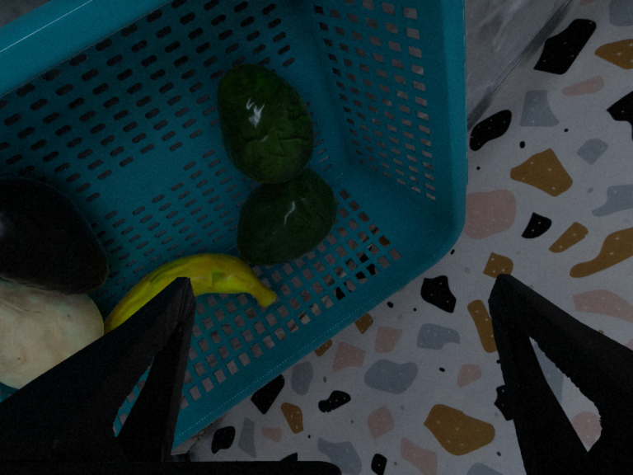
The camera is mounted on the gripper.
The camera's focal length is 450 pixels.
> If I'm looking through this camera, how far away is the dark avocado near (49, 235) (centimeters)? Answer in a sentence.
In this image, the depth of the dark avocado near (49, 235) is roughly 23.1 cm.
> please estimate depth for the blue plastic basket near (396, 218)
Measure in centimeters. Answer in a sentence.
Along the camera's viewing axis, the blue plastic basket near (396, 218) is 35.5 cm out.
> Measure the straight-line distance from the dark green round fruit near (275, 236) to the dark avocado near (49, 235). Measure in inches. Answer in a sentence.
Measured in 3D, the distance from the dark green round fruit near (275, 236) to the dark avocado near (49, 235) is 5.3 in.
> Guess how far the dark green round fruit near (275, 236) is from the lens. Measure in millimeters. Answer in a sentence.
The distance between the lens and the dark green round fruit near (275, 236) is 312 mm.
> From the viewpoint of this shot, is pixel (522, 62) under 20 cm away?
No
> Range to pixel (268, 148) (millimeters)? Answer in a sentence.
In this image, the depth of pixel (268, 148) is roughly 261 mm.
